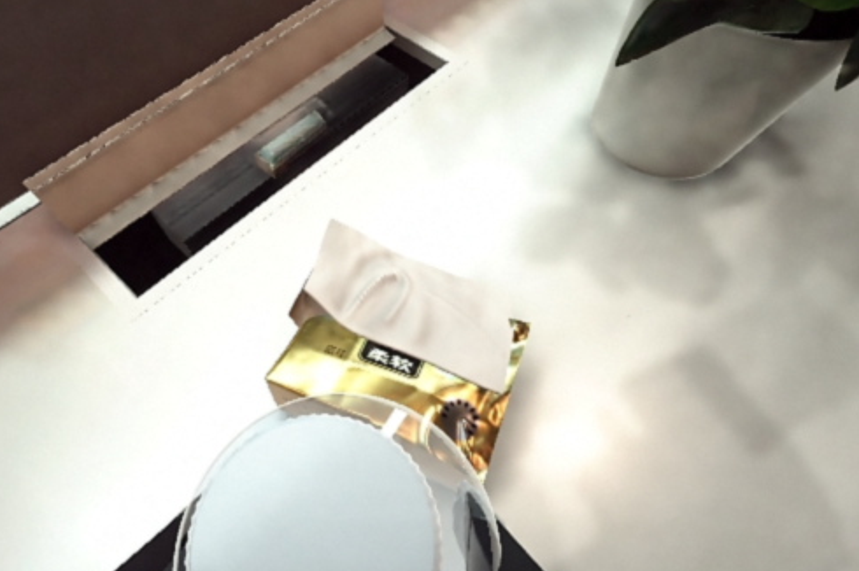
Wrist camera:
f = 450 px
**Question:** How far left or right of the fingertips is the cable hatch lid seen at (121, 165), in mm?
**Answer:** 196 mm to the left

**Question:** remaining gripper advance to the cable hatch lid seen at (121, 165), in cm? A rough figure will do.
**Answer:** 30 cm

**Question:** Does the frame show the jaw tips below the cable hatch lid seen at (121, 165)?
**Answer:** yes

